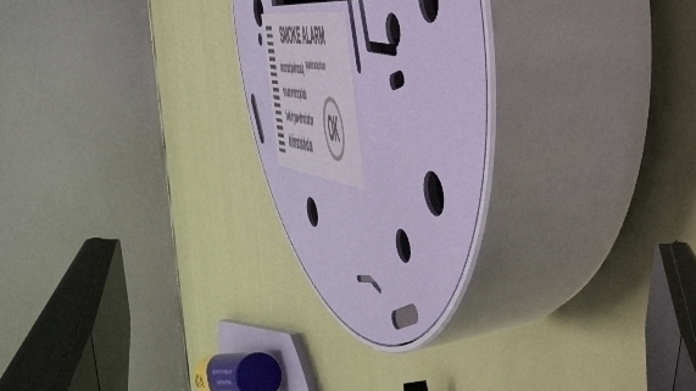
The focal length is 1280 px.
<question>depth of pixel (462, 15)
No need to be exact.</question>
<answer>6 inches</answer>
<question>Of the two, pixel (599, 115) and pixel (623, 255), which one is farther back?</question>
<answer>pixel (623, 255)</answer>
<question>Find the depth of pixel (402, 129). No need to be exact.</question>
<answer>7 inches</answer>
